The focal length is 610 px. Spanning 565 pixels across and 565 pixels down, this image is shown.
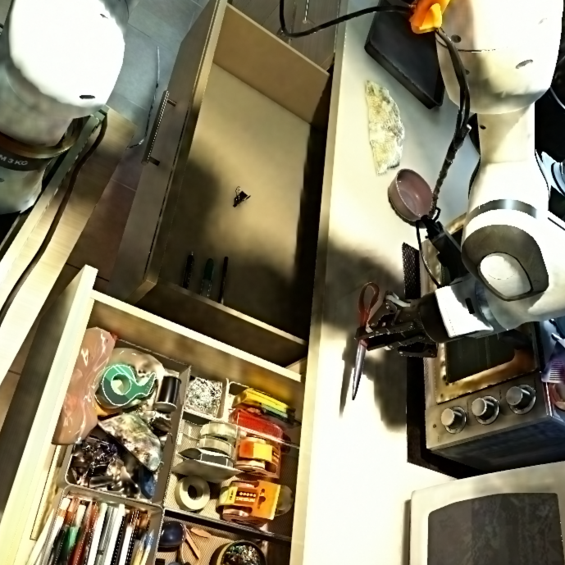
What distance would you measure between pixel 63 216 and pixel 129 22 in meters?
1.685

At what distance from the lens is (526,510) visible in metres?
0.751

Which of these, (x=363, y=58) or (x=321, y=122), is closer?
(x=363, y=58)

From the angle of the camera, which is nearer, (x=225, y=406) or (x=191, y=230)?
(x=225, y=406)

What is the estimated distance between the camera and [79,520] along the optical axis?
0.820 metres

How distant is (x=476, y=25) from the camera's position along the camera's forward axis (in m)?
0.518

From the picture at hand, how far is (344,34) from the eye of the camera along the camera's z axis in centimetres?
143.7

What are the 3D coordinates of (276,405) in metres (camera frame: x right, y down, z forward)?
(-0.010, 0.216, 1.062)

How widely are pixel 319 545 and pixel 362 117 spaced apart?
885 mm

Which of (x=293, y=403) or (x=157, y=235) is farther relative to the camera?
(x=293, y=403)

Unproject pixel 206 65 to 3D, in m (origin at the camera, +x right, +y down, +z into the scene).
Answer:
(-0.143, -0.408, 1.147)

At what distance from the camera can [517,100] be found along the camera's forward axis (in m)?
0.563

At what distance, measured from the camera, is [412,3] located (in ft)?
1.607

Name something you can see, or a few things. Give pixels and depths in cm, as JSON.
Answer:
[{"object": "tape dispenser", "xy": [120, 371], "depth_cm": 89.4}]

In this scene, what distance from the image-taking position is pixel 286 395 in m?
1.065

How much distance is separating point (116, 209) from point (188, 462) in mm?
1246

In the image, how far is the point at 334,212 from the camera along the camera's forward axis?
3.733 ft

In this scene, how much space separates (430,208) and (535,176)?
1.799 feet
